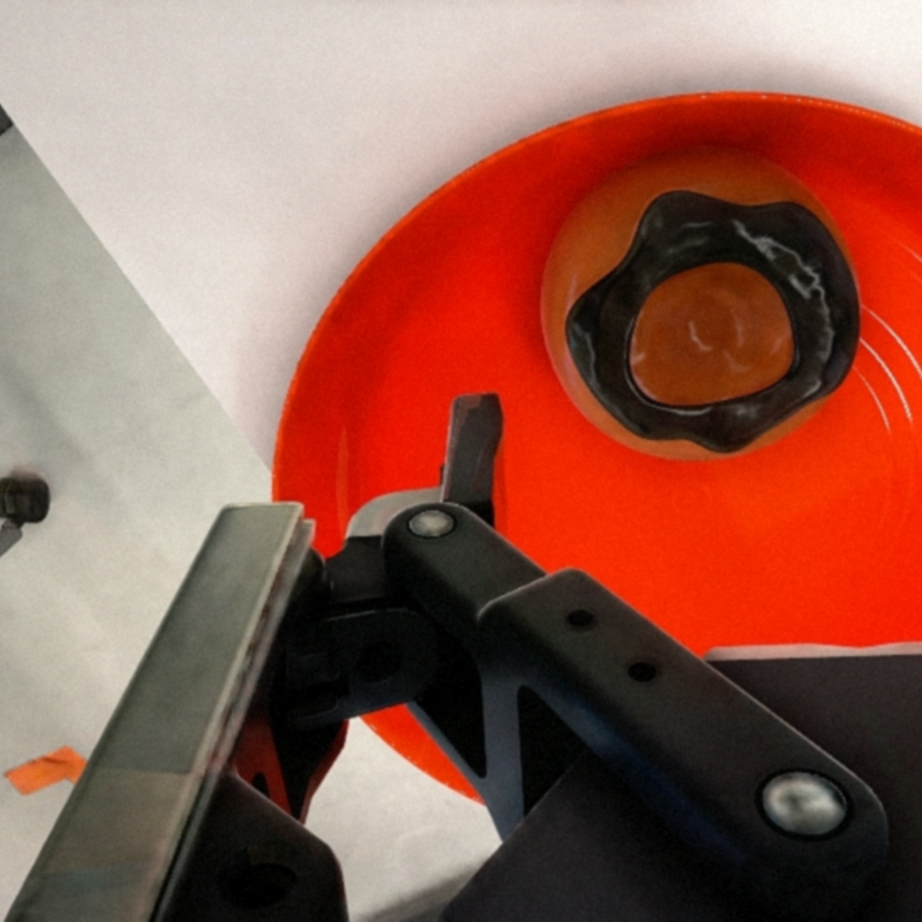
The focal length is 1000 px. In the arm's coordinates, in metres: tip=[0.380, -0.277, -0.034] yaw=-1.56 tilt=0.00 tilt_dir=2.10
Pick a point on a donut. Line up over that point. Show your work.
Donut: pixel (719, 250)
Where the gripper would land: (702, 359)
Gap right in the image ~ 0.001 m
Gap up in the image ~ 0.023 m
Image right, in the arm's axes = (cos(yaw), sin(yaw)) = (cos(-1.56), sin(-1.56)) = (0.011, -1.000)
Image up, in the arm's axes = (-sin(yaw), cos(yaw)) = (1.000, 0.011)
Move = gap right * image right + gap up * image up = 0.001 * (0.011, -1.000) + 0.023 * (1.000, 0.011) = (0.023, -0.001) m
Target = tip + move = (0.380, -0.277) + (0.023, -0.001) = (0.403, -0.278) m
Distance to move = sqrt(0.023**2 + (-0.001)**2) = 0.023 m
Lined up before the move (within 0.02 m)? 0.023 >= 0.02, so no
